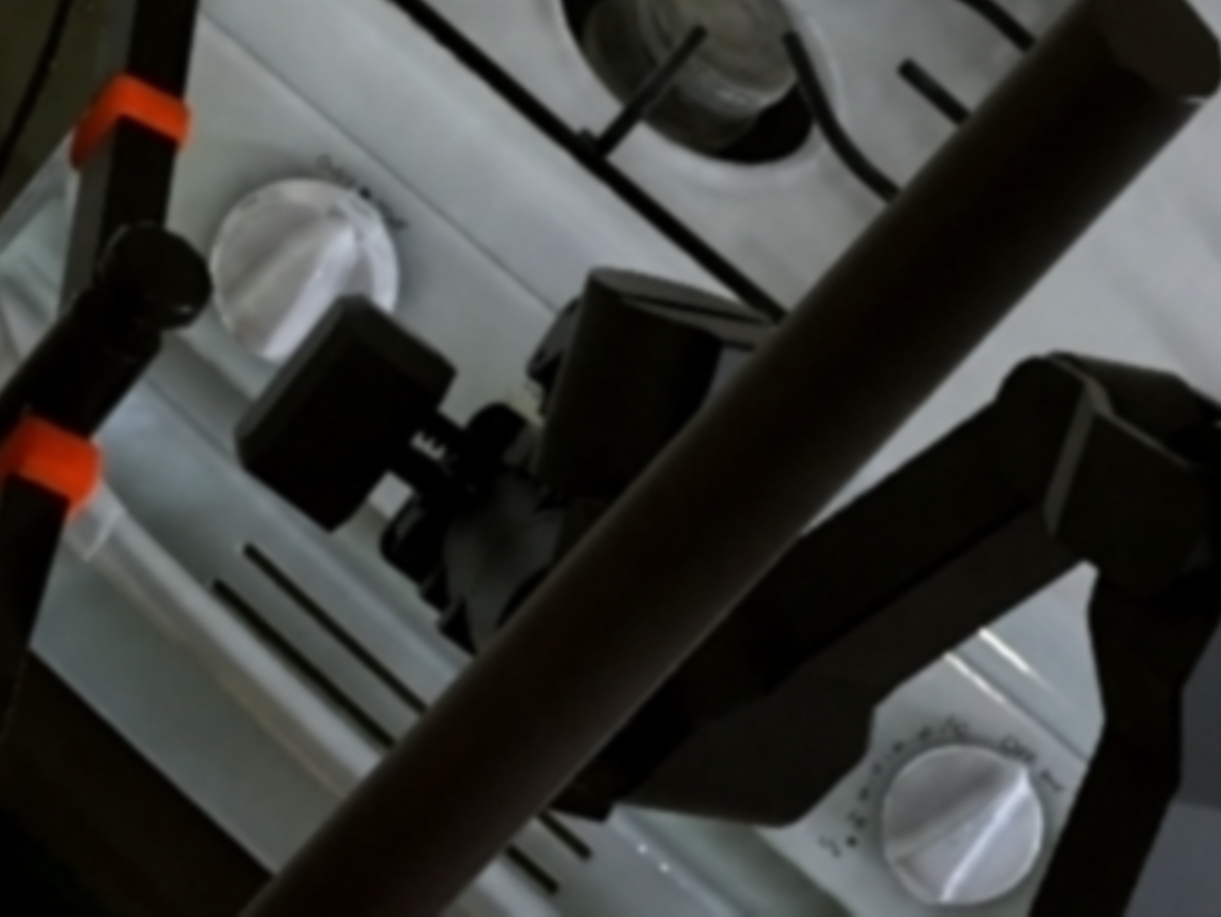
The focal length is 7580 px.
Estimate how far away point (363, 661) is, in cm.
247.1
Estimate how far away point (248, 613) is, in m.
2.483
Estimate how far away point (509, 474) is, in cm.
224.7
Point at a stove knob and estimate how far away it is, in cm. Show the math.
Position in the image: (968, 798)
Edge pixels: (881, 824), (1043, 824)
Size in the image = 1043 - 881 = 162 px
Real size ≈ 5.1 cm
Distance = focal length · real size / size in the image = 7580 · 5.1 / 162 = 238.6 cm
